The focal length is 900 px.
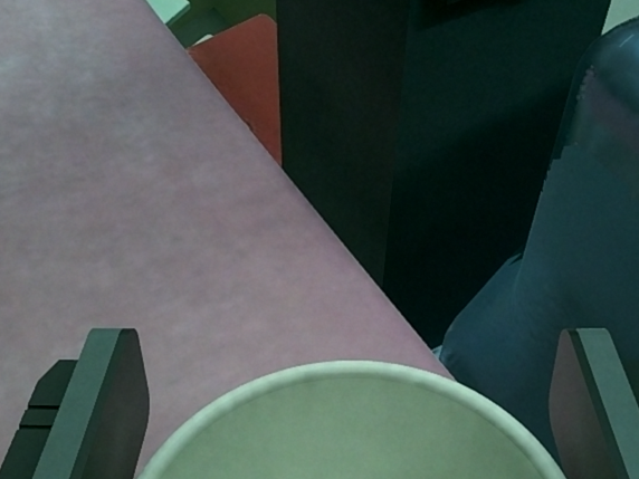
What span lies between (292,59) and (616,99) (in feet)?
0.850

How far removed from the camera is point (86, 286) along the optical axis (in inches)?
11.87

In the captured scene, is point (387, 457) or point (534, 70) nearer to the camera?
point (387, 457)

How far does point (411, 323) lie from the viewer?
640 mm

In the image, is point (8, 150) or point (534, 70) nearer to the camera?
point (8, 150)

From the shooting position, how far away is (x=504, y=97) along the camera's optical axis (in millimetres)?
511

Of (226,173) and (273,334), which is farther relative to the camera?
(226,173)

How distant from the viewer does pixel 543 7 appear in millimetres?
474

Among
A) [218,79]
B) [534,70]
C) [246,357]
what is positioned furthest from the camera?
[218,79]

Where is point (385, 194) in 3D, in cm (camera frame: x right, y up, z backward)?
(3.9, 2.6, -52.6)

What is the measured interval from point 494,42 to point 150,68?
0.192 meters

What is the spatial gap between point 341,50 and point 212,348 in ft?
0.876

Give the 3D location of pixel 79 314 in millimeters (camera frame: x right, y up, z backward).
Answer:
(-78, -24, -294)

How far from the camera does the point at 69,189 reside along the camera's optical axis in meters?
0.331

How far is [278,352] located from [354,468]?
0.113 m

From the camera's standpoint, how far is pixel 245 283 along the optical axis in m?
0.303

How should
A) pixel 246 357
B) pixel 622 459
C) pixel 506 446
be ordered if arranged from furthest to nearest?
pixel 246 357 > pixel 506 446 > pixel 622 459

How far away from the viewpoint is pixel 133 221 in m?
0.321

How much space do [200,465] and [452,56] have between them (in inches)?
13.73

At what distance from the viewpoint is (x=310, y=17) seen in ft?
1.731

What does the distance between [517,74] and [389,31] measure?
9.4 centimetres

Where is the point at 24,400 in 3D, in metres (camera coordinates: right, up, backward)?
(-0.089, -0.048, -0.273)

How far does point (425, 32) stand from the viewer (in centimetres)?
44.1
